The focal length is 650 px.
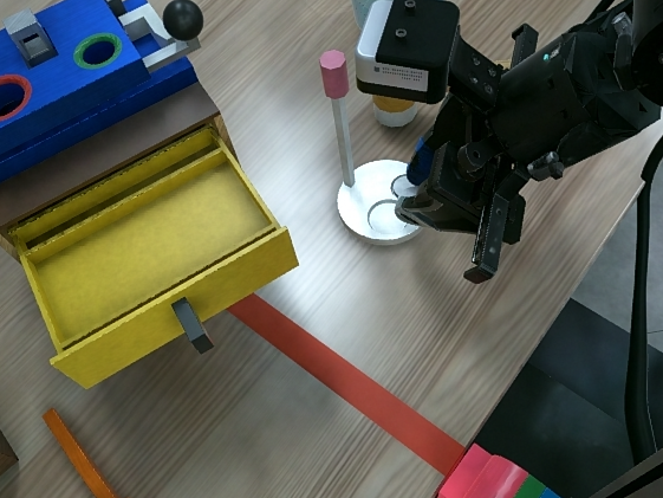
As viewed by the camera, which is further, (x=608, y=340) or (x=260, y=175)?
(x=608, y=340)

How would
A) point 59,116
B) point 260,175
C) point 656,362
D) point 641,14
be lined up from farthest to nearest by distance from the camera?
point 656,362 > point 260,175 > point 59,116 > point 641,14

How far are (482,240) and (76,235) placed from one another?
0.726 feet

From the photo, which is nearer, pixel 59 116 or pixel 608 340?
pixel 59 116

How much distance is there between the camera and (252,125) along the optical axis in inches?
19.81

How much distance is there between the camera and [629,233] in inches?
48.67

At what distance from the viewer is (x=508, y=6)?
0.536 metres

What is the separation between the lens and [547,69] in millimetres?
288

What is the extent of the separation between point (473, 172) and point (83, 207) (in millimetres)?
220

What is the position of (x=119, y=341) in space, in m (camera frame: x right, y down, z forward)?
(-0.104, 0.045, 0.317)

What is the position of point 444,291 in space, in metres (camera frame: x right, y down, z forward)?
(0.073, 0.027, 0.417)

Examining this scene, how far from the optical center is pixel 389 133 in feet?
1.591

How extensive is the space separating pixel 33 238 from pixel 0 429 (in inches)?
5.07

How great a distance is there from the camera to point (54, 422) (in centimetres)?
39.4

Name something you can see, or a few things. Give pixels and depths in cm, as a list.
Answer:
- white disc [359,187]: 45.3 cm
- box [175,240]: 35.7 cm
- orange bar [91,476]: 37.1 cm

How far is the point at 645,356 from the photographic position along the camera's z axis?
0.484 meters

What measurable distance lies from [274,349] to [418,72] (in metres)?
0.200

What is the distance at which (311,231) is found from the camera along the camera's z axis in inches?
17.73
